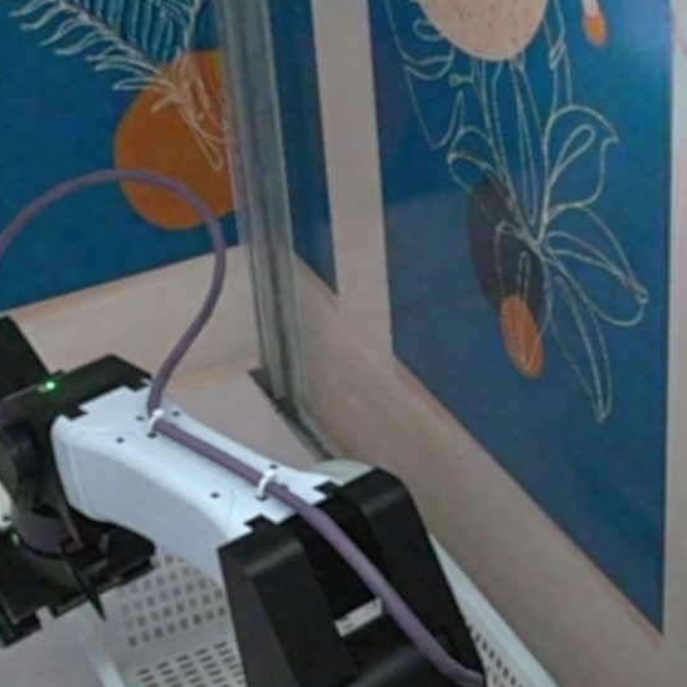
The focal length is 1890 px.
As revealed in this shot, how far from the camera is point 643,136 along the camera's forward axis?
1088mm

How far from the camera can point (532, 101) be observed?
3.962 ft

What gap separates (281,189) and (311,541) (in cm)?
92.0

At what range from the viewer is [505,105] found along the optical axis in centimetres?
124.7

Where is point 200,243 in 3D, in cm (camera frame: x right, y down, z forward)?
(-13.0, -9.0, 174.2)

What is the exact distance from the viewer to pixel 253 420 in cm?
173.5

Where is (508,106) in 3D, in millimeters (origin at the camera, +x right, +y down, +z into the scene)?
(107, -153, 1242)

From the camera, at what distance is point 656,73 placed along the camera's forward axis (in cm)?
105.6

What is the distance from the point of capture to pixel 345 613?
85.0 centimetres

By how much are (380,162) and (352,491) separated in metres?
0.671

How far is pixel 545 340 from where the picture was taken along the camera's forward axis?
4.219 ft

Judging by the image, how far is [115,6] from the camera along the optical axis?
5.275ft

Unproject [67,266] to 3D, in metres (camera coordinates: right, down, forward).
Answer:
(-0.245, -0.068, 1.695)

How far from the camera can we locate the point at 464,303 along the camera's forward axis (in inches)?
55.15
